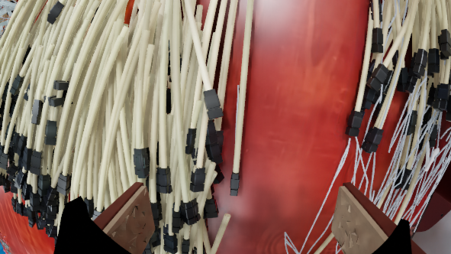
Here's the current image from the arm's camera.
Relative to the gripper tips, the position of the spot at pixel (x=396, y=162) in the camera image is higher.
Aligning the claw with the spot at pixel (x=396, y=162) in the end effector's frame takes 6.0 in right and 1.1 in down.
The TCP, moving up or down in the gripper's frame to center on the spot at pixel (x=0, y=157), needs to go 1.0 in down.
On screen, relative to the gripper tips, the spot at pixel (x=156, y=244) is lower.
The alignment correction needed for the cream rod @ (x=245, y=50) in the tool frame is 0.1 in right and 2.8 in up.
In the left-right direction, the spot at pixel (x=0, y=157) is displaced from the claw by 11.1 in left.
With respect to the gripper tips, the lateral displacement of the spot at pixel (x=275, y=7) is 1.1 in right.
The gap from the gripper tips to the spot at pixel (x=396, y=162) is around 7.3 in.
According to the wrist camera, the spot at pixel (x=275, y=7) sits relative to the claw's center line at 4.4 in up.
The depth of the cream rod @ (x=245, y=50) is 6.7 in.
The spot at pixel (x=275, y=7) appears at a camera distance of 7.1 in.
